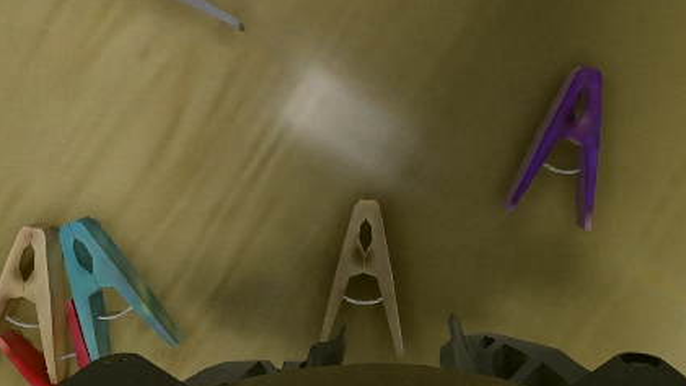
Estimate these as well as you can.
| distance camera to the blue clothespin @ (88, 243) | 20.1 centimeters |
| the beige clothespin @ (43, 287) or the spot at (546, 365) farther away | the beige clothespin @ (43, 287) |
| estimated depth of the spot at (602, 372) | 8.1 centimeters |
| the purple clothespin @ (587, 166) depth from viewpoint | 18.6 centimeters |
| lens-to-spot at (217, 15) distance | 18.9 centimeters |
| the spot at (124, 263) distance from viewpoint | 20.8 centimeters |
